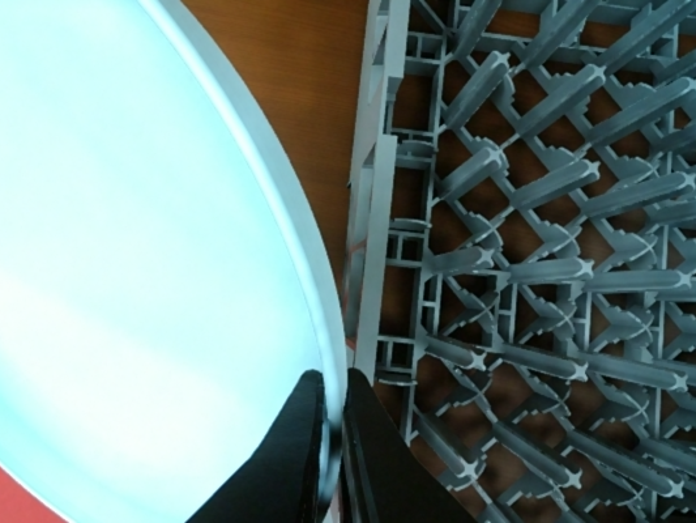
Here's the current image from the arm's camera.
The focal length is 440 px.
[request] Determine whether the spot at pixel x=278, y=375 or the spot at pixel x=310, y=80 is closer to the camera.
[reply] the spot at pixel x=278, y=375
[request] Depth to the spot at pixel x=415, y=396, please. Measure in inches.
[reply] about 12.2 in
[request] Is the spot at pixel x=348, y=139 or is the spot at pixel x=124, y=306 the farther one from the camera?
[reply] the spot at pixel x=348, y=139
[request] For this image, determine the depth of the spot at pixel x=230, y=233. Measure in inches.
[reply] about 3.7 in
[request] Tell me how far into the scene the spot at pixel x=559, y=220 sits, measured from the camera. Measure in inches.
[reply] about 13.0 in
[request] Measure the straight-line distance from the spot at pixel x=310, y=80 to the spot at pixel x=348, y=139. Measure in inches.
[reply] about 2.0 in
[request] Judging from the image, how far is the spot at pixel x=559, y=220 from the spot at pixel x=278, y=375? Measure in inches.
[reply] about 11.4 in
